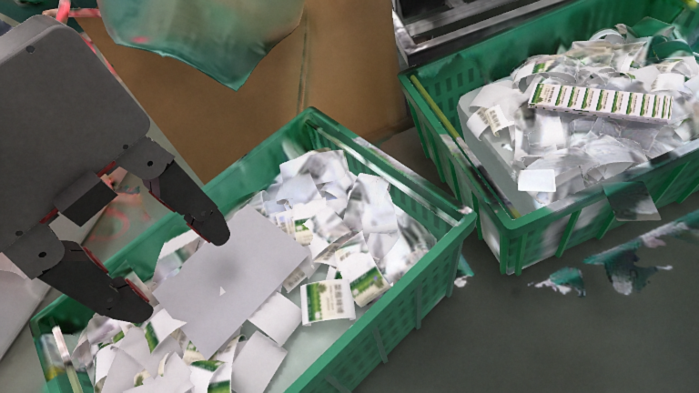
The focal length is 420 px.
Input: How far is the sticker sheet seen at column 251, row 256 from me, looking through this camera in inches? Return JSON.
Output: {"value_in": 24.4}
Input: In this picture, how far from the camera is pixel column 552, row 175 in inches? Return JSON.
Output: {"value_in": 23.2}
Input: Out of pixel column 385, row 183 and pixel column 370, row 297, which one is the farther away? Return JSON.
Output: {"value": "pixel column 385, row 183"}
